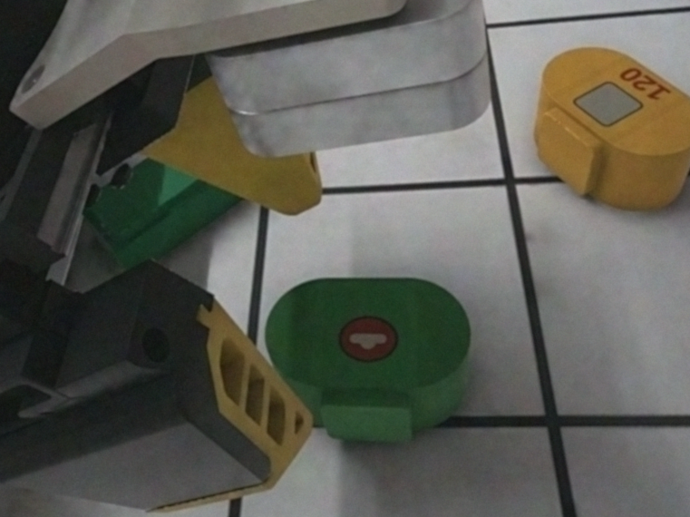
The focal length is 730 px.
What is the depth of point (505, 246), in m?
0.28
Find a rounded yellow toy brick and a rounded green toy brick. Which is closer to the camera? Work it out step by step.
Rounded yellow toy brick: at (618, 163), depth ≈ 26.3 cm
Rounded green toy brick: at (403, 356), depth ≈ 21.9 cm
Comparison: 21.9 < 26.3
Closer to the camera: rounded green toy brick
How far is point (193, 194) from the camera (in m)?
0.29
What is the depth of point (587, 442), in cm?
22.6
